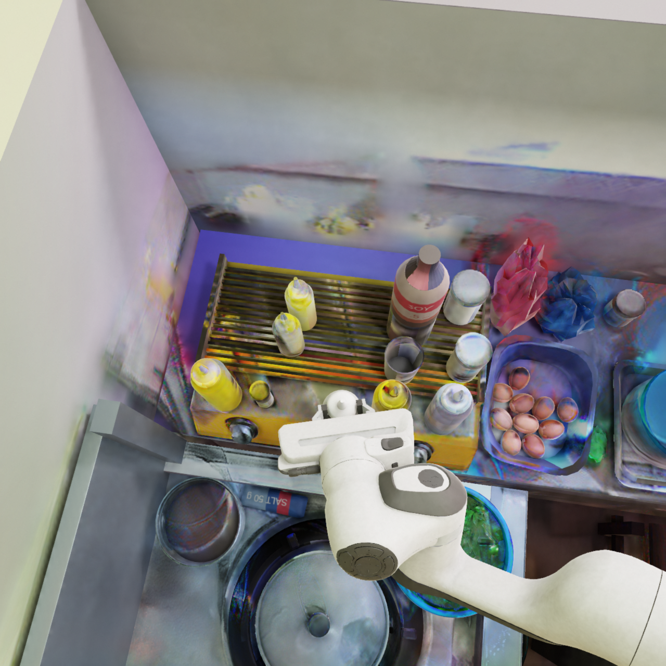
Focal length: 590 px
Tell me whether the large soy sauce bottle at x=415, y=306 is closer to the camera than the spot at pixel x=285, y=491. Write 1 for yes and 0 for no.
1
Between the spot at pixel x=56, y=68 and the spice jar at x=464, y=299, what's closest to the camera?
spot at pixel x=56, y=68
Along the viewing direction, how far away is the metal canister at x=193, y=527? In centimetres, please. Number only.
119.5
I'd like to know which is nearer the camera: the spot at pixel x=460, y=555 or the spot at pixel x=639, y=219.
spot at pixel x=460, y=555
